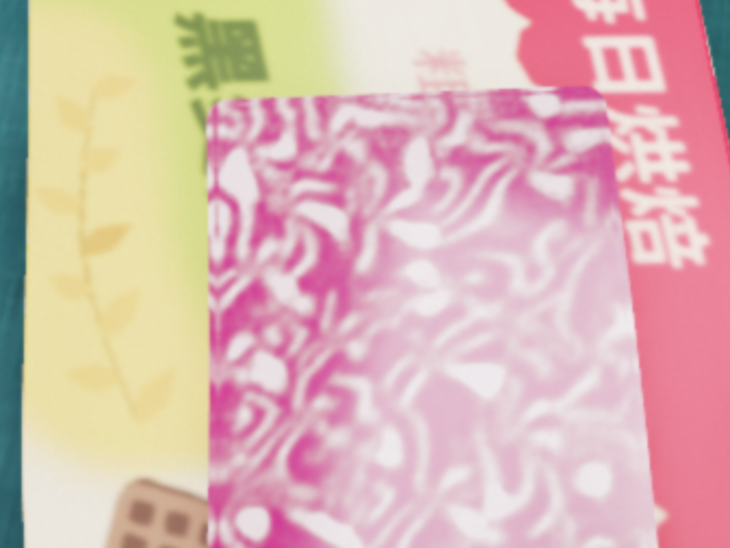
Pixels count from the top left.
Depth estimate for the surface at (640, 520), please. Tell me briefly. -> It's about 7.2 in away.
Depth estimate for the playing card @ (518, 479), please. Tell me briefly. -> It's about 7.2 in away.
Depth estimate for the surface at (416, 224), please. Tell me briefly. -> It's about 7.6 in away.
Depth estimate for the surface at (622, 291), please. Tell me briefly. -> It's about 7.5 in away.
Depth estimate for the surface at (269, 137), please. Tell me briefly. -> It's about 7.8 in away.
